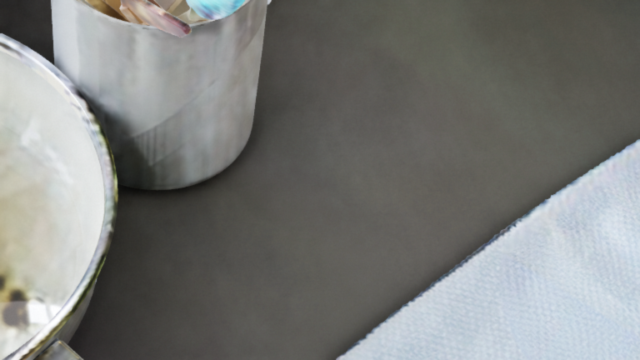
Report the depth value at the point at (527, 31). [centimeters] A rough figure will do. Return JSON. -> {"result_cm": 103}
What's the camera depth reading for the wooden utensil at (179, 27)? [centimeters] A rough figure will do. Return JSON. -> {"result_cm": 72}
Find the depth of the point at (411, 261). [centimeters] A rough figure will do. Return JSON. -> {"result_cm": 90}
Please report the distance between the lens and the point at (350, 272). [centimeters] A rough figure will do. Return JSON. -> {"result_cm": 89}
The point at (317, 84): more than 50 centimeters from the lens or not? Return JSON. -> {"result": true}
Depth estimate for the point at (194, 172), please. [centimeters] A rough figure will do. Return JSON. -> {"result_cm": 91}
